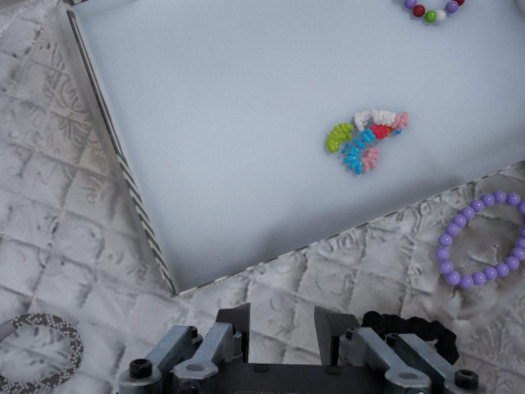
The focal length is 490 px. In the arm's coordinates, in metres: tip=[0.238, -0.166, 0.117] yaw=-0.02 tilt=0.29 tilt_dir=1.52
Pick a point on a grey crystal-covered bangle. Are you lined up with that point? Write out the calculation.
Grey crystal-covered bangle: at (5, 329)
Going straight down, the gripper lands at: (273, 308)
Offset right in the image ≈ -0.179 m
Offset up in the image ≈ -0.020 m
Image right, in the arm's axes = (cos(yaw), sin(yaw)) = (cos(-0.02), sin(-0.02)) = (1.000, -0.020)
Image up, in the arm's axes = (-sin(yaw), cos(yaw)) = (0.020, 1.000)
Move = offset right × image right + offset up × image up = -0.179 × (1.000, -0.020) + (-0.020) × (0.020, 1.000) = (-0.179, -0.016) m
Goal = tip + move = (0.238, -0.166) + (-0.179, -0.016) = (0.059, -0.182) m
Length of the move = √((-0.179)² + (-0.016)²) = 0.180 m
Lined up (within 0.02 m)? 0.180 ≥ 0.02, so no
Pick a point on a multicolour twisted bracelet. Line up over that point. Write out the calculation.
Multicolour twisted bracelet: at (385, 124)
Going straight down, the gripper lands at: (273, 308)
Offset right in the image ≈ 0.078 m
Offset up in the image ≈ 0.133 m
Image right, in the arm's axes = (cos(yaw), sin(yaw)) = (cos(-0.02), sin(-0.02)) = (1.000, -0.020)
Image up, in the arm's axes = (-sin(yaw), cos(yaw)) = (0.020, 1.000)
Move = offset right × image right + offset up × image up = 0.078 × (1.000, -0.020) + 0.133 × (0.020, 1.000) = (0.081, 0.131) m
Goal = tip + move = (0.238, -0.166) + (0.081, 0.131) = (0.319, -0.035) m
Length of the move = √(0.081² + 0.131²) = 0.154 m
Lined up to begin with (within 0.02 m)? 0.154 ≥ 0.02, so no
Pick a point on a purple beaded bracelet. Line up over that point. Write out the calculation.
Purple beaded bracelet: at (446, 268)
Going straight down, the gripper lands at: (273, 308)
Offset right in the image ≈ 0.119 m
Offset up in the image ≈ 0.031 m
Image right, in the arm's axes = (cos(yaw), sin(yaw)) = (cos(-0.02), sin(-0.02)) = (1.000, -0.020)
Image up, in the arm's axes = (-sin(yaw), cos(yaw)) = (0.020, 1.000)
Move = offset right × image right + offset up × image up = 0.119 × (1.000, -0.020) + 0.031 × (0.020, 1.000) = (0.120, 0.029) m
Goal = tip + move = (0.238, -0.166) + (0.120, 0.029) = (0.358, -0.137) m
Length of the move = √(0.120² + 0.029²) = 0.123 m
Lined up to begin with (within 0.02 m)? 0.123 ≥ 0.02, so no
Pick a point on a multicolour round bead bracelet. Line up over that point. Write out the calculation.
Multicolour round bead bracelet: at (454, 6)
Going straight down, the gripper lands at: (273, 308)
Offset right in the image ≈ 0.134 m
Offset up in the image ≈ 0.233 m
Image right, in the arm's axes = (cos(yaw), sin(yaw)) = (cos(-0.02), sin(-0.02)) = (1.000, -0.020)
Image up, in the arm's axes = (-sin(yaw), cos(yaw)) = (0.020, 1.000)
Move = offset right × image right + offset up × image up = 0.134 × (1.000, -0.020) + 0.233 × (0.020, 1.000) = (0.139, 0.230) m
Goal = tip + move = (0.238, -0.166) + (0.139, 0.230) = (0.377, 0.064) m
Length of the move = √(0.139² + 0.230²) = 0.269 m
Lined up to begin with (within 0.02 m)? 0.269 ≥ 0.02, so no
